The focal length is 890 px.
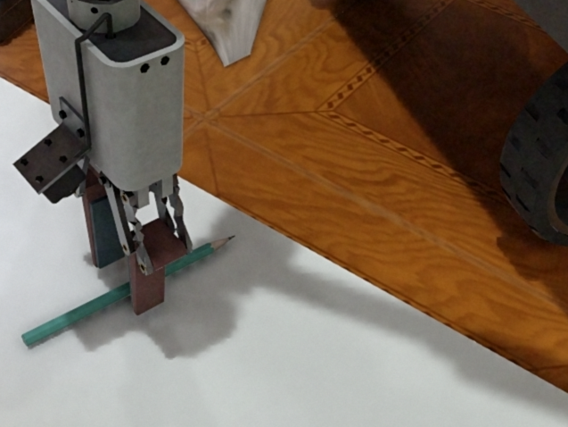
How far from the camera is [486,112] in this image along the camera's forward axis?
790mm

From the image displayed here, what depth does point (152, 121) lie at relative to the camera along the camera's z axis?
441 millimetres

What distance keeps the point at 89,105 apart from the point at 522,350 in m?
0.34

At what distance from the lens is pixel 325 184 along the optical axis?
0.71 metres

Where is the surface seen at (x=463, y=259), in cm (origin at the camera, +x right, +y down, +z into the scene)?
(13.3, 3.4, 66.0)

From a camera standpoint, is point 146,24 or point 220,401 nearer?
point 146,24

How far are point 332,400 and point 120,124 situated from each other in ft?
0.72

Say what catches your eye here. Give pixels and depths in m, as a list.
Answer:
- green pencil (41,330): 0.551 m

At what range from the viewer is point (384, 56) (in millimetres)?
839

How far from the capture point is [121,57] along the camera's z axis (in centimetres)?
41.4

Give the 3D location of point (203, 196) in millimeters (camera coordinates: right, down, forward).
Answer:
(-59, -12, 657)

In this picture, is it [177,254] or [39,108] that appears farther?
[39,108]

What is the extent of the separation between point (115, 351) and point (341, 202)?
22.6 centimetres

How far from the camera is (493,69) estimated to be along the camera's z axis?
83.8 centimetres

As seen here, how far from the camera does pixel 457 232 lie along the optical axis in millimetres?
680

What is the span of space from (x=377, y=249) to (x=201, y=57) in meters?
0.27

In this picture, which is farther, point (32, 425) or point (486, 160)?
point (486, 160)

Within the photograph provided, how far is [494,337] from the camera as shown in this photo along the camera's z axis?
61.0cm
